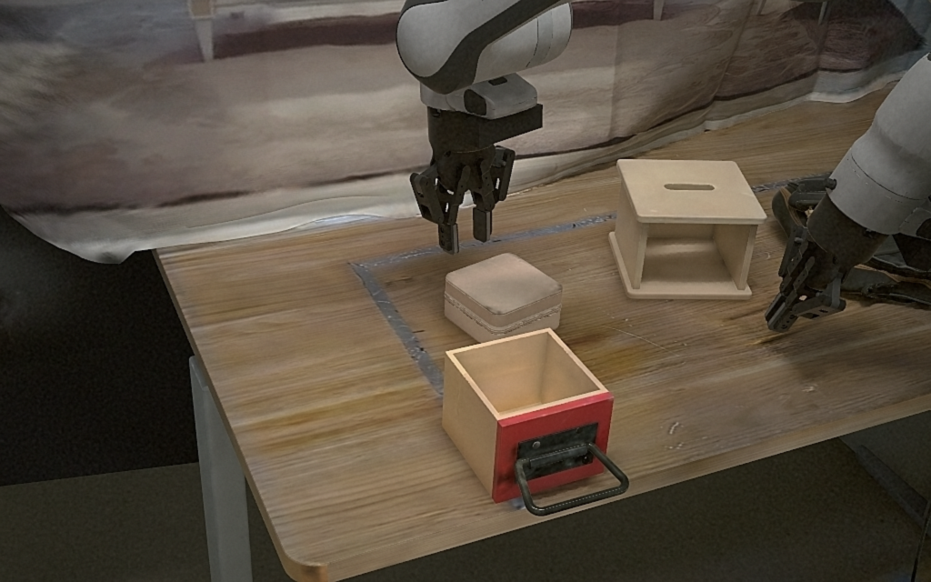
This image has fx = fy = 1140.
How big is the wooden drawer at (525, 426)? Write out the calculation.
Physical size ≈ 15.9 cm
Edges: (454, 443), (612, 406)
Size in pixels = √((612 - 454)² + (443 - 406)²) = 162 px
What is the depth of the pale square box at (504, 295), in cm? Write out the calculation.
Physical size ≈ 13.3 cm
Edges: (444, 307), (561, 285)
Size in pixels = √((561 - 444)² + (307 - 285)²) = 119 px
Distance = focal length · physical size / size in pixels = 1140 · 13.3 / 119 = 127.4 cm
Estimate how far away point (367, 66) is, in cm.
144.1
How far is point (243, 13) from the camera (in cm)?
134.7
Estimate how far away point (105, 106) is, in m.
1.304
